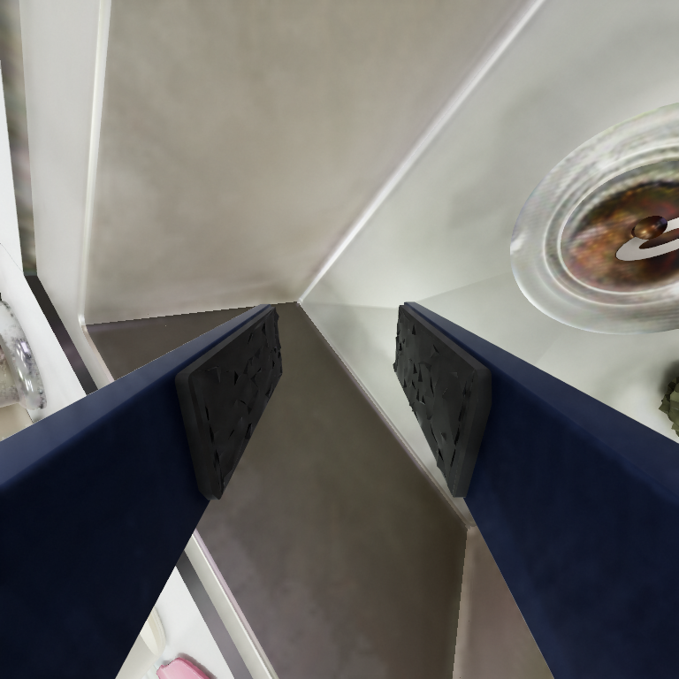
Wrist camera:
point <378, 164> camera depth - 20 cm
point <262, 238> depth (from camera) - 19 cm
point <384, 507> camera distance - 22 cm
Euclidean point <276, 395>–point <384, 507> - 14 cm
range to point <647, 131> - 16 cm
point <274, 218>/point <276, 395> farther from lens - point <276, 395>
